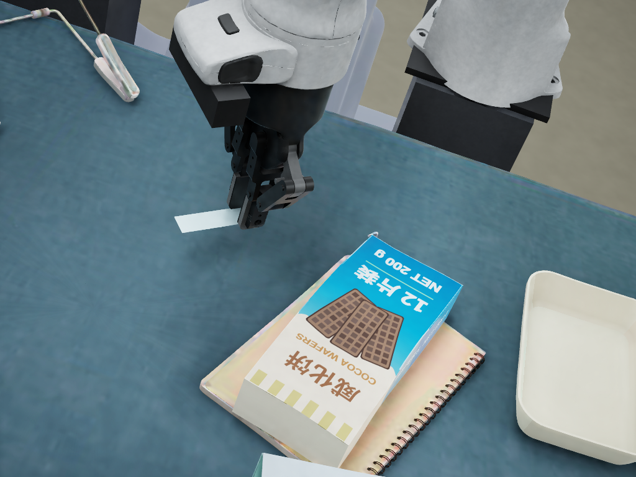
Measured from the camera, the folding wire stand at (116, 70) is 1120 mm away.
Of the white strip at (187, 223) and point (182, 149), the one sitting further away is point (182, 149).
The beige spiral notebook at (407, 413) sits 938 mm from the camera.
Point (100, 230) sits 1005 mm from the camera.
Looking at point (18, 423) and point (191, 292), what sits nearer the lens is point (18, 423).
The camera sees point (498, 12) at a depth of 1215 mm.
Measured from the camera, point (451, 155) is 1200 mm away.
